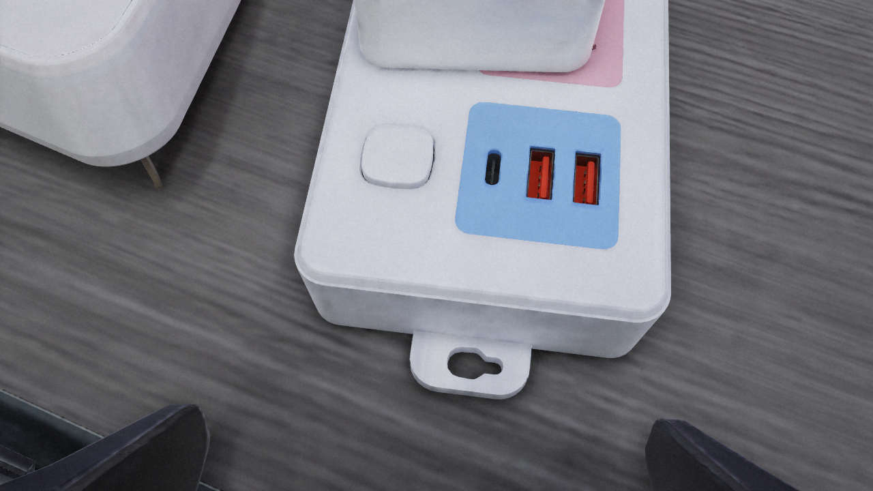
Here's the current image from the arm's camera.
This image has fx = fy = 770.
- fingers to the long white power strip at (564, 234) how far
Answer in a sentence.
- The Euclidean distance from the gripper fingertips to the long white power strip at (564, 234) is 1.8 inches.
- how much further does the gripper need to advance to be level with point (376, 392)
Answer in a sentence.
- The forward offset of point (376, 392) from the gripper's fingertips along the gripper's pointing direction is 0.8 inches.
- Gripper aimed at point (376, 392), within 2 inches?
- Yes.
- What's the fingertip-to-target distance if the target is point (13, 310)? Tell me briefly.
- The distance separating point (13, 310) from the fingertips is 4.3 inches.
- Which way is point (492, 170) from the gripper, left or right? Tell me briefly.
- Point (492, 170) lies to the gripper's right.
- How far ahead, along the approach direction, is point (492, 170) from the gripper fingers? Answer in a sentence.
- In the pointing direction, the distance still to close between the jaws and point (492, 170) is 2.0 inches.
